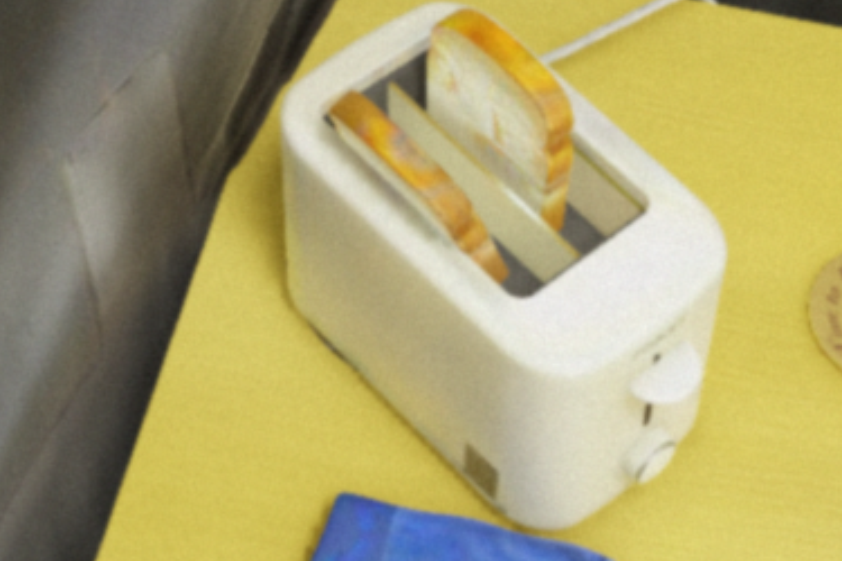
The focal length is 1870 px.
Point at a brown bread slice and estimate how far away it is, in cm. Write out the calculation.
Location: (463, 232)
Endpoints: (337, 101), (502, 258)
Span in pixels = sqrt((502 - 337)**2 + (258 - 101)**2) = 228 px
True span ~ 10.8 cm
Depth = focal length * true span / span in pixels = 1870 * 10.8 / 228 = 88.6 cm
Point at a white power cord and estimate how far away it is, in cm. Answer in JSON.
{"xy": [555, 52], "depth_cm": 110.1}
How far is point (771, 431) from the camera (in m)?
1.012
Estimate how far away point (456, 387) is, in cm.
89.8
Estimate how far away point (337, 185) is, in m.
0.867
